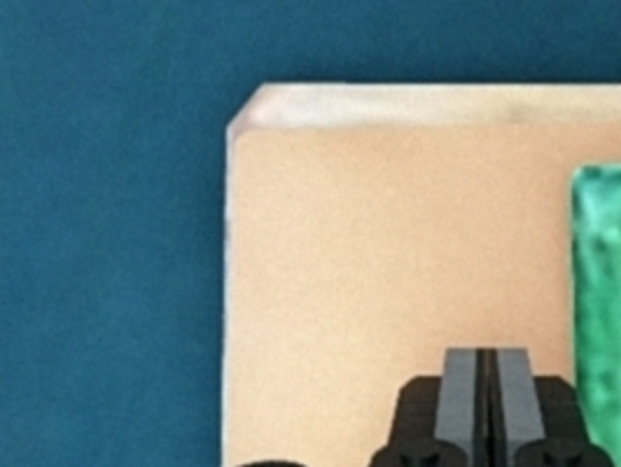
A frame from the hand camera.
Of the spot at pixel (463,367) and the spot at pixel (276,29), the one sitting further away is the spot at pixel (276,29).
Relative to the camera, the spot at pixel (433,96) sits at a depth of 17.8 cm.
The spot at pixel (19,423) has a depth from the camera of 18.6 cm.
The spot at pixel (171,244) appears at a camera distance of 18.8 cm.
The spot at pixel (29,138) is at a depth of 19.7 cm.
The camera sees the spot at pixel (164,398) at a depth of 18.2 cm.
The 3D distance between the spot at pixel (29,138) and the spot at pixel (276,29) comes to 5.3 cm.
